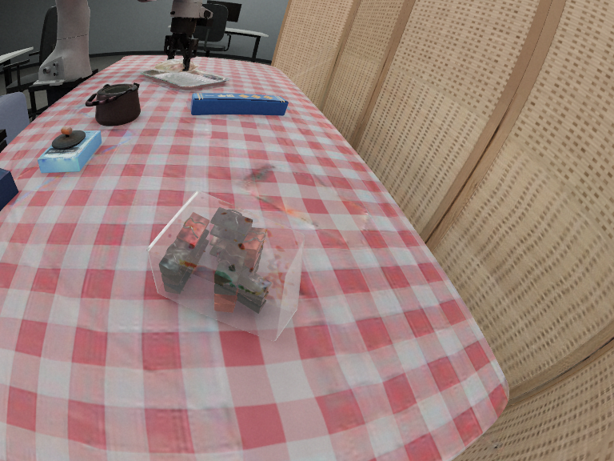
Distance of the black teapot located at (125,101) from the lens? A rough figure will do. Reply in plain English. Answer: It's roughly 37 centimetres from the lens.
I want to know how far point (474,242) is from the long blue cookie package located at (259,102). A rough figure will do. Reply in plain English. Answer: Approximately 60 centimetres.
Do you think the clear container located at (242,271) or the long blue cookie package located at (259,102) is closer to the camera? Reply in plain English. Answer: Closer: the clear container
In terms of distance to the camera, which is greater: point (536,170) or the light blue box located at (53,164)? Reply in plain English. Answer: point (536,170)
